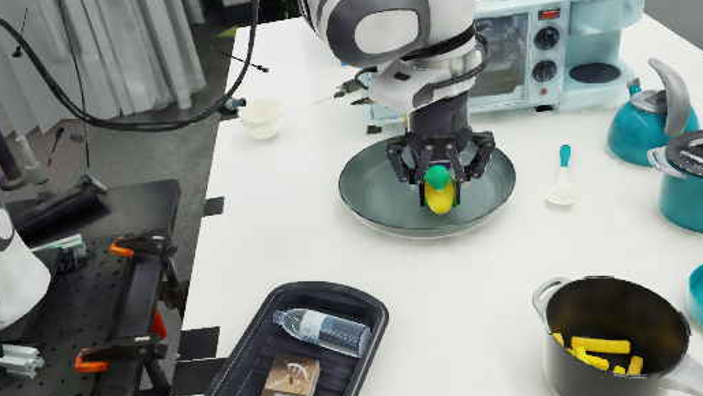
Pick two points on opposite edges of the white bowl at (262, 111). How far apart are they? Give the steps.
True span ≈ 7.9 cm
Opposite edges: (239, 113), (280, 113)
Span in pixels = 280 - 239 = 41 px
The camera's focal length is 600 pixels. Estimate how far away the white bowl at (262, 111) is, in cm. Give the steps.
Distance from the camera = focal length · true span / span in pixels = 600 · 7.9 / 41 = 115.6 cm
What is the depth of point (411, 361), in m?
0.658
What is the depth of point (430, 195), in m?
0.817
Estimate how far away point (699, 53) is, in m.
1.091
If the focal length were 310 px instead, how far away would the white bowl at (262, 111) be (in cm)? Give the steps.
Distance from the camera = focal length · true span / span in pixels = 310 · 7.9 / 41 = 59.7 cm
